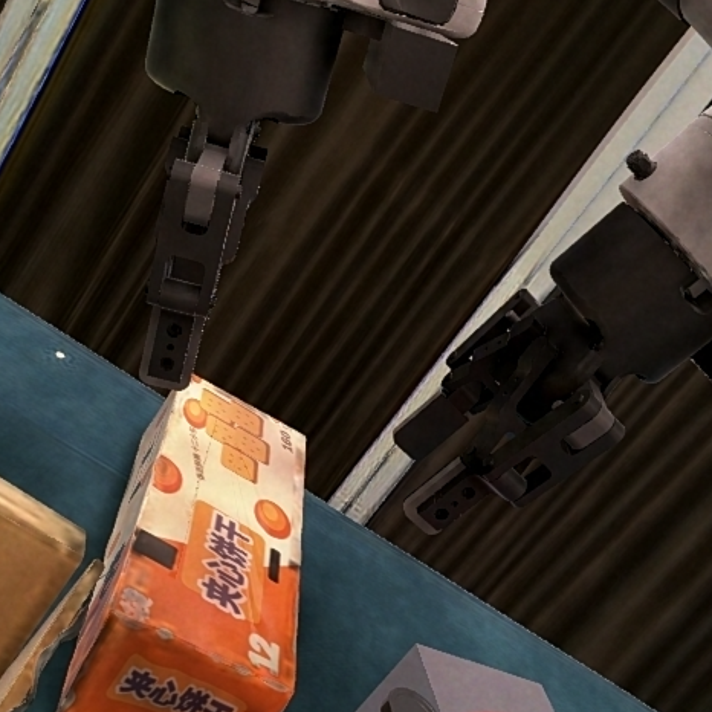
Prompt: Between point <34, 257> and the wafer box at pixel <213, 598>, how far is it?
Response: 49.2 cm.

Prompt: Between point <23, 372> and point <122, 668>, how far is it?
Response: 24.0 cm.

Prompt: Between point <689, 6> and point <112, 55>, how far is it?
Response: 49.9 cm.

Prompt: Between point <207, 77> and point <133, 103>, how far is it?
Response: 42.0 cm.

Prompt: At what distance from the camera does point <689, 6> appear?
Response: 31.4 cm.

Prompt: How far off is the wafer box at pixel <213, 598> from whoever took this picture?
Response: 39.1 cm.

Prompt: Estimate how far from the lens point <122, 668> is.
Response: 36.0 cm.

